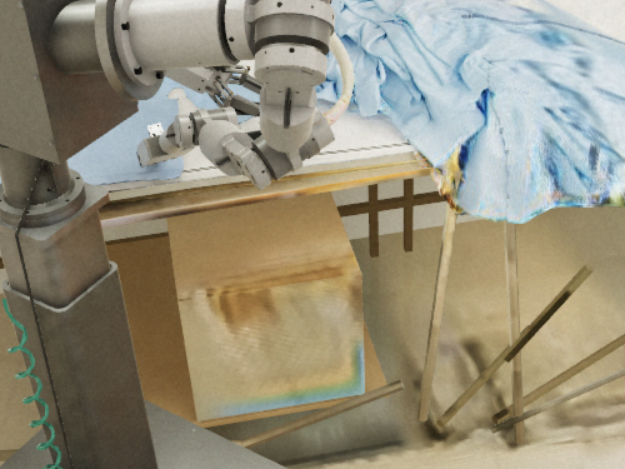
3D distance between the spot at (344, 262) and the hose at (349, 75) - 1.4 ft
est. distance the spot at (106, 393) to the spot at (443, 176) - 2.8 ft
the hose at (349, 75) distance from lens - 7.1 ft
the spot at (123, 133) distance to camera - 7.4 ft
